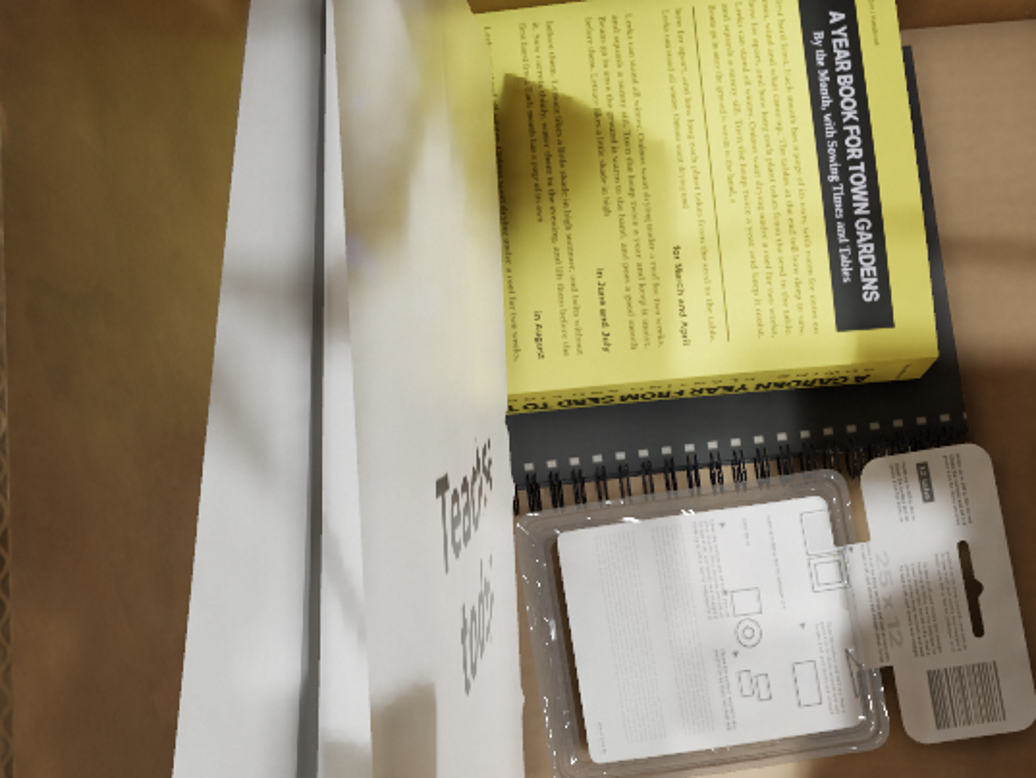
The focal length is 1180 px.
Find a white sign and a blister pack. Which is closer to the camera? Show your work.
White sign: at (396, 732), depth ≈ 19.8 cm
Blister pack: at (741, 601), depth ≈ 41.5 cm
Depths: 19.8 < 41.5
Closer: white sign
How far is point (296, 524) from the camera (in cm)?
19.4
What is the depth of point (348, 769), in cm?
19.2
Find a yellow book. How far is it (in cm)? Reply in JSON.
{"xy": [672, 151], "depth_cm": 41.0}
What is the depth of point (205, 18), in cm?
31.1
